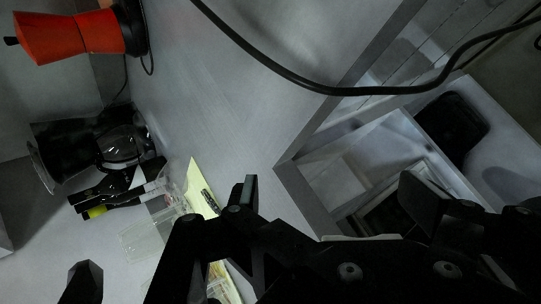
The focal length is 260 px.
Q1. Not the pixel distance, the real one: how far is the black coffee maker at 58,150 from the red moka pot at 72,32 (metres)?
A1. The distance is about 0.485 metres.

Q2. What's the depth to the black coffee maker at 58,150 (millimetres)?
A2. Looks like 851 millimetres.

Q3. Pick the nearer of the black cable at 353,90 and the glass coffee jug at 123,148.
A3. I'd say the black cable.

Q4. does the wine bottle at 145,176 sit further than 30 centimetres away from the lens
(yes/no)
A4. yes

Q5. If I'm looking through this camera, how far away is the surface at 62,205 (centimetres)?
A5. It's 94.3 centimetres away.

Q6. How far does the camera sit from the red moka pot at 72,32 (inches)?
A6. The red moka pot at 72,32 sits about 21.1 inches away.

